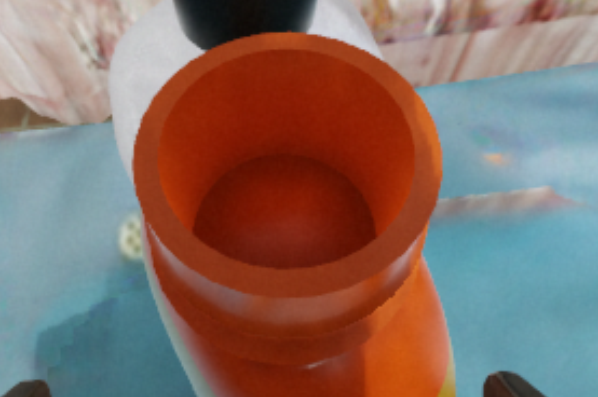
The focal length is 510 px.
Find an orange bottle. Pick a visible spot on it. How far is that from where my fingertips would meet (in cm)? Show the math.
Where the fingertips would meet: at (265, 396), depth: about 9.8 cm
Orange bottle: at (288, 134), depth: about 5.7 cm
Ahead = object depth - fingertip depth = 5.7 - 9.8 = -4.1 cm
Right of the fingertips: about 0.1 cm
Down from the fingertips: about -4.8 cm
Total distance = sqrt(ahead^2 + right^2 + down^2) = sqrt((-4.1)^2 + 0.1^2 + (-4.8)^2) = 6.3 cm
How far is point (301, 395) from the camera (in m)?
0.049
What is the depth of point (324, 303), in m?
0.036
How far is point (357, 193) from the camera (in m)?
0.057
